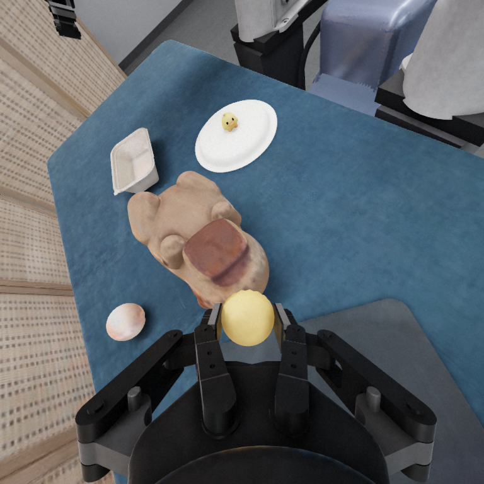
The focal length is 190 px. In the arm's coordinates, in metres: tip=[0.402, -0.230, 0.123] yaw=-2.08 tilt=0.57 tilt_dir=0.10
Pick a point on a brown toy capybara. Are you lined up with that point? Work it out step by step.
Brown toy capybara: pixel (178, 241)
Where the gripper would land: (275, 312)
Gap right in the image ≈ -0.081 m
Gap up in the image ≈ 0.078 m
Image right, in the arm's axes = (cos(yaw), sin(yaw)) = (cos(-2.08), sin(-2.08)) = (-0.487, -0.873)
Image up, in the arm's axes = (-sin(yaw), cos(yaw)) = (0.873, -0.487)
Move = gap right × image right + gap up × image up = -0.081 × (-0.487, -0.873) + 0.078 × (0.873, -0.487) = (0.108, 0.033) m
Target = tip + move = (0.402, -0.230) + (0.108, 0.033) = (0.510, -0.197) m
Distance to move = √(0.108² + 0.033²) = 0.113 m
Lined up (within 0.02 m)? 0.113 ≥ 0.02, so no
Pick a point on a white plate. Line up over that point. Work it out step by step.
White plate: pixel (218, 143)
Where the gripper would land: (275, 312)
Gap right in the image ≈ -0.101 m
Gap up in the image ≈ 0.350 m
Image right, in the arm's axes = (cos(yaw), sin(yaw)) = (cos(-2.08), sin(-2.08)) = (-0.487, -0.873)
Image up, in the arm's axes = (-sin(yaw), cos(yaw)) = (0.873, -0.487)
Move = gap right × image right + gap up × image up = -0.101 × (-0.487, -0.873) + 0.350 × (0.873, -0.487) = (0.355, -0.082) m
Target = tip + move = (0.402, -0.230) + (0.355, -0.082) = (0.757, -0.312) m
Distance to move = √(0.355² + (-0.082)²) = 0.364 m
Already lined up (within 0.02 m)? 0.364 ≥ 0.02, so no
